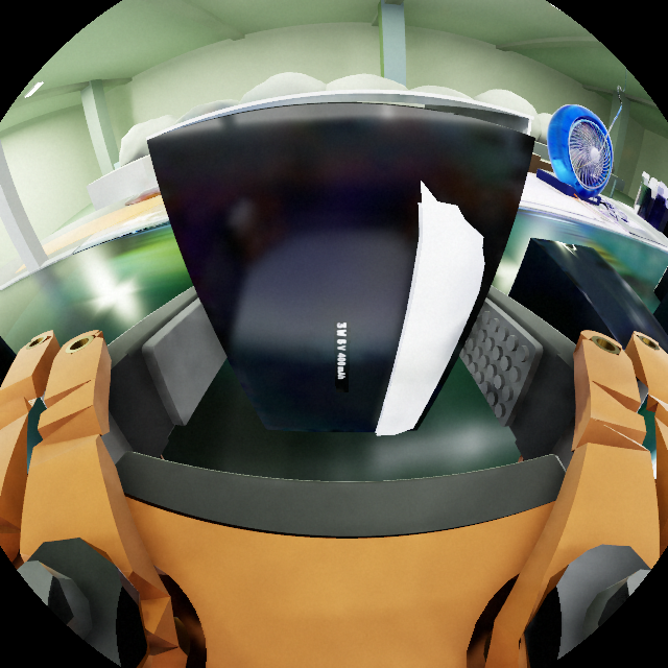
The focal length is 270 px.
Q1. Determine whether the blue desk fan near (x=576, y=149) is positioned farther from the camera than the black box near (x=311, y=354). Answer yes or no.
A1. Yes

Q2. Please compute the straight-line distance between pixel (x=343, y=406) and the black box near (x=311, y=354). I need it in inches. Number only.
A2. 1.2

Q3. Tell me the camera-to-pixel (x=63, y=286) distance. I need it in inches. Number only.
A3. 11.2

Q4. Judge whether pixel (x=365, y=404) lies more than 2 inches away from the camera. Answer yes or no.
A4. Yes

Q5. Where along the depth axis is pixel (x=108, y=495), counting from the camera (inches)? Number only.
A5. 0.5

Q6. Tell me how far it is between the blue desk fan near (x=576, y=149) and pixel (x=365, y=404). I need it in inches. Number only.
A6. 32.5

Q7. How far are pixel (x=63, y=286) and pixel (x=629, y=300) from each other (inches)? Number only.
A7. 25.8

